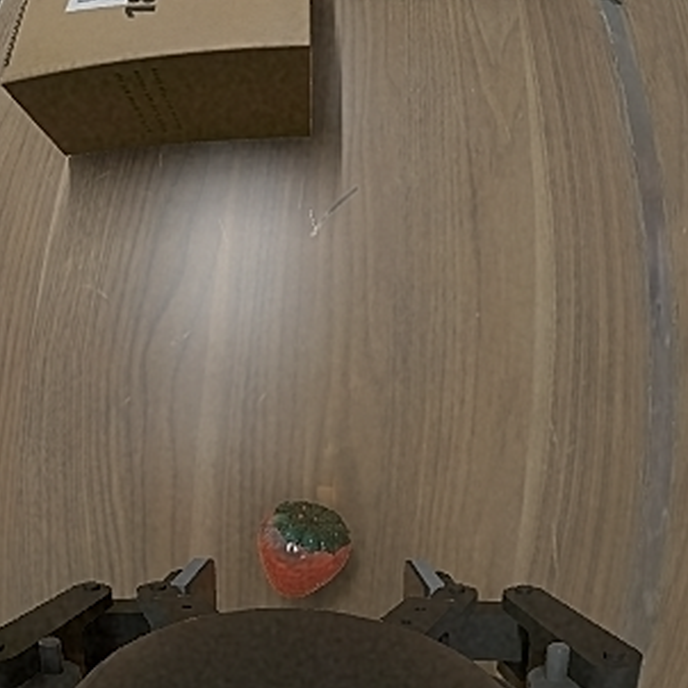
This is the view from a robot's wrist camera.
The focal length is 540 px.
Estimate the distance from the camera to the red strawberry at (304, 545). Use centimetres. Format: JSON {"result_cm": 22.4}
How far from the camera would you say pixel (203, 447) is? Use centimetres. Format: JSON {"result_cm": 27.0}
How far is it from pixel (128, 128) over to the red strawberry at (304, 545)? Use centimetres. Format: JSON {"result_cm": 23.2}
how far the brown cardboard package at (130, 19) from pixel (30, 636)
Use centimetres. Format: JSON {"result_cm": 24.6}
